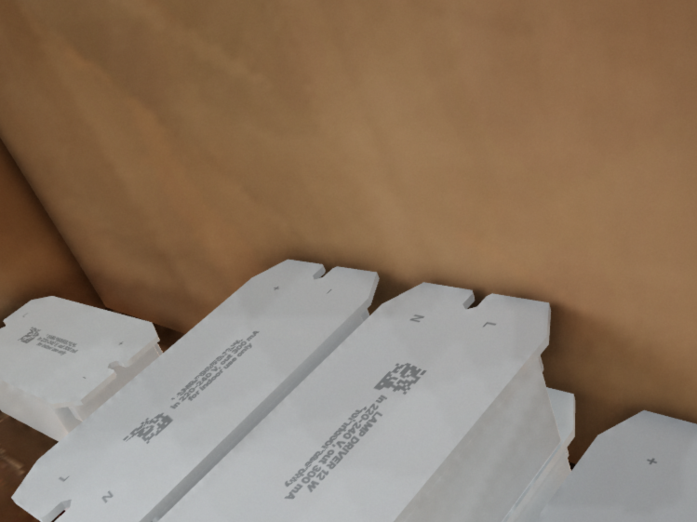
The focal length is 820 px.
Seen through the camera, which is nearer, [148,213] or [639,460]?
[639,460]

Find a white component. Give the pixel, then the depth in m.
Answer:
[386,435], 0.137 m

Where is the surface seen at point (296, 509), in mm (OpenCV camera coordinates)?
(-8, 40, 129)

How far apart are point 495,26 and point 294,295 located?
0.08 metres

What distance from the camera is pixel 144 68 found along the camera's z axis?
7.81 inches

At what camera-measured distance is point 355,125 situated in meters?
0.16

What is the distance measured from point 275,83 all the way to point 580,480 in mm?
96

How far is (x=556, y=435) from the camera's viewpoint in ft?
0.50

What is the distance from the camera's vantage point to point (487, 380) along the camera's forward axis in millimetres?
140

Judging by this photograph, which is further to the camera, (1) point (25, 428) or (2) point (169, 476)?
(1) point (25, 428)

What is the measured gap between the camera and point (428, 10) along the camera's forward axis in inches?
5.24

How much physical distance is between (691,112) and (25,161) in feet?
0.78

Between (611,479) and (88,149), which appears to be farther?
(88,149)

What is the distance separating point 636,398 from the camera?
15.4 centimetres

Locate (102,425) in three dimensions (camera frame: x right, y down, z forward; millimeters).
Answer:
(-51, 34, 168)

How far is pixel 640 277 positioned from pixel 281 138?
0.266ft

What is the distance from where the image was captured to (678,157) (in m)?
0.12

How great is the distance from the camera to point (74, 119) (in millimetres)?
242
